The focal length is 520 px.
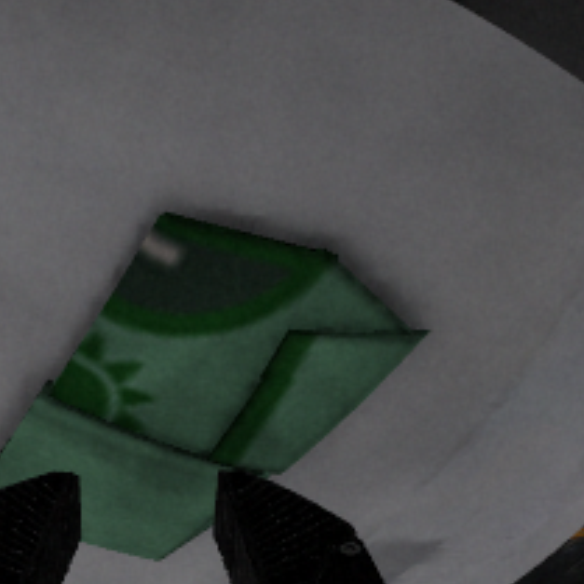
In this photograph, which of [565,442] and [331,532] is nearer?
[331,532]

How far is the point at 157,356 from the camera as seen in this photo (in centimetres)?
26.7

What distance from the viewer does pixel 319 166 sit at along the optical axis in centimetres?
23.4

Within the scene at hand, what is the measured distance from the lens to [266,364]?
0.279 metres

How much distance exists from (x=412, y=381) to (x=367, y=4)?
0.738 ft

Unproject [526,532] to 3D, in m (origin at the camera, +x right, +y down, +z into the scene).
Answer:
(0.282, 0.293, 0.545)

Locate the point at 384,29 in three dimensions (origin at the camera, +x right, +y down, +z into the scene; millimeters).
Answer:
(44, -109, 205)

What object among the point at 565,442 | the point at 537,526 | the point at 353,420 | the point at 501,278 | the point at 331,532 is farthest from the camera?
the point at 537,526

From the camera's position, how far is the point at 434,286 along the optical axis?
0.951 ft

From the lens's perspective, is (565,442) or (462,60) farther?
(565,442)

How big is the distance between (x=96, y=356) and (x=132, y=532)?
6.88 inches

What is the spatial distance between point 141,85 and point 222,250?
83 mm

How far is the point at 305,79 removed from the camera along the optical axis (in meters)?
0.210

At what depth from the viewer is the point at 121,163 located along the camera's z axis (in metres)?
0.214

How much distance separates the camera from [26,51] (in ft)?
0.582

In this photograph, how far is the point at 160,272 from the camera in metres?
0.239

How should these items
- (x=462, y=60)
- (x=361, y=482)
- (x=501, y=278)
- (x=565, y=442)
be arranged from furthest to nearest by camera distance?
(x=565, y=442) > (x=361, y=482) > (x=501, y=278) > (x=462, y=60)

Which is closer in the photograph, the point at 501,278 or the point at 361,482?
the point at 501,278

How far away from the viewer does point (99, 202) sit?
0.223 m

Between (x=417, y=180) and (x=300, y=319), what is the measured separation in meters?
0.089

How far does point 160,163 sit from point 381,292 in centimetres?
13.6

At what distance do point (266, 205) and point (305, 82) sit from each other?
0.195ft

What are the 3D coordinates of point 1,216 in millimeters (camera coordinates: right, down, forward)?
(-135, -31, 217)
